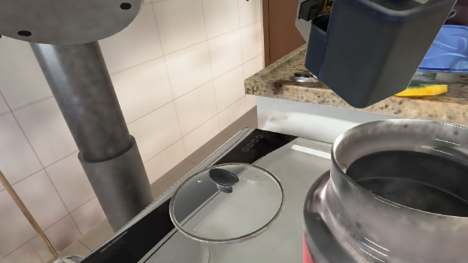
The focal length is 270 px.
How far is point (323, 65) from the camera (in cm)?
36.8
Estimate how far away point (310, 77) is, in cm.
70.2
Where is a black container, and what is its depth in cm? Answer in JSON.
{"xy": [381, 31], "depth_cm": 27.0}
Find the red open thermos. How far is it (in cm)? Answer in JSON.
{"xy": [458, 212], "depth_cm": 14.0}
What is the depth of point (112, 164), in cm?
71.3
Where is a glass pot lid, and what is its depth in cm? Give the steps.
Pixel: (213, 211)
Endpoints: (170, 218), (284, 189)
Size in pixels = sqrt((284 - 170)**2 + (218 - 189)**2) = 118 px
True size ~ 19.8 cm
Depth = focal length * true size / size in pixels = 270 * 19.8 / 118 = 45.3 cm
